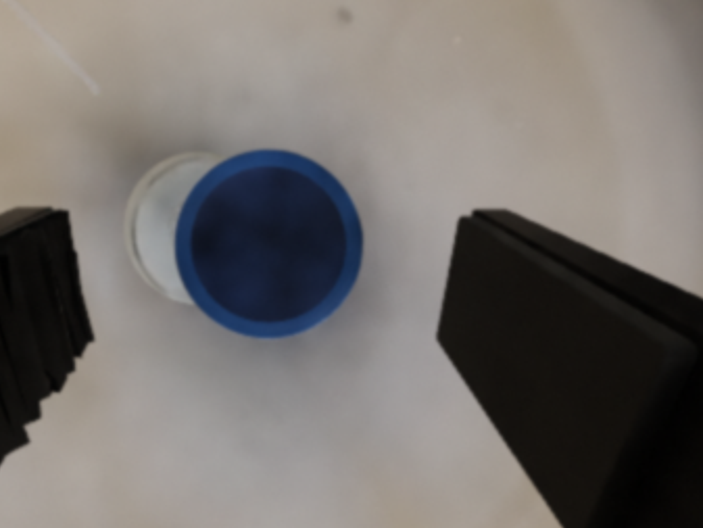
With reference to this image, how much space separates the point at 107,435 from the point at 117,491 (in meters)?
0.024

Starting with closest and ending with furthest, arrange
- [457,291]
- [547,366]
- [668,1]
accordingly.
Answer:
[547,366] → [457,291] → [668,1]

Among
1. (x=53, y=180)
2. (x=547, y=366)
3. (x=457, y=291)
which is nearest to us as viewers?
(x=547, y=366)

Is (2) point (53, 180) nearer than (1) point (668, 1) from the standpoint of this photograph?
Yes

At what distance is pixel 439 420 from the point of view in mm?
184

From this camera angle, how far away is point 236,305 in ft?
0.323

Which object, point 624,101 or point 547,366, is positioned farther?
point 624,101

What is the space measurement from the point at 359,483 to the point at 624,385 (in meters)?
0.157

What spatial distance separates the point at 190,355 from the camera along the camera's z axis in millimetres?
170

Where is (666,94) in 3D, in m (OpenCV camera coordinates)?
(0.116, -0.063, 0.185)

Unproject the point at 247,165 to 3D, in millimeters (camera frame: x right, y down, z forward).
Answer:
(-26, -23, 99)

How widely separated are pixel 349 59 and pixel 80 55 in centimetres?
10.6

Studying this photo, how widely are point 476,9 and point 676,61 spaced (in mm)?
75

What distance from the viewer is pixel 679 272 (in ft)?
0.623

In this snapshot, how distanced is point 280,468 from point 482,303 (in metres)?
0.138

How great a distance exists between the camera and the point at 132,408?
16.0cm

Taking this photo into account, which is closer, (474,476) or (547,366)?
(547,366)

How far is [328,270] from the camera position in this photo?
0.103 m

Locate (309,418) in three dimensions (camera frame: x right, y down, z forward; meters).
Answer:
(-0.019, 0.067, 0.176)

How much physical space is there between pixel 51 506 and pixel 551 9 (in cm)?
28.0

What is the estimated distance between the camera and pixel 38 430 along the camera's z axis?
147 mm

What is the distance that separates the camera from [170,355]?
16.8 cm

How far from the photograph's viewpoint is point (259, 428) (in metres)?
0.172
